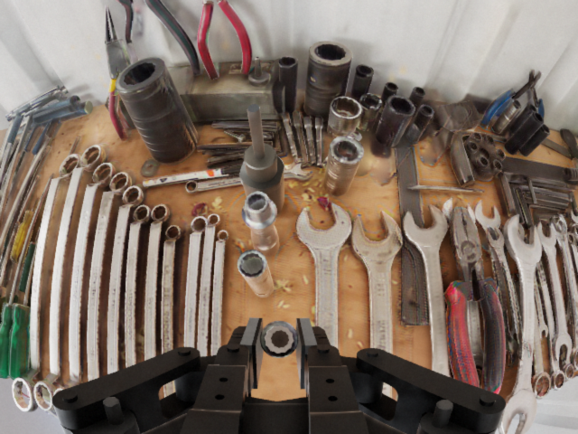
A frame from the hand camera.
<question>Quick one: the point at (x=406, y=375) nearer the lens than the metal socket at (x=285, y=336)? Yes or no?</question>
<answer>yes</answer>
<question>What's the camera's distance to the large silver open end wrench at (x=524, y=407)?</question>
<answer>17.7 cm</answer>
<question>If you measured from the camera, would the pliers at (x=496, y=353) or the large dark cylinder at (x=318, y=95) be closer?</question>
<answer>the pliers</answer>
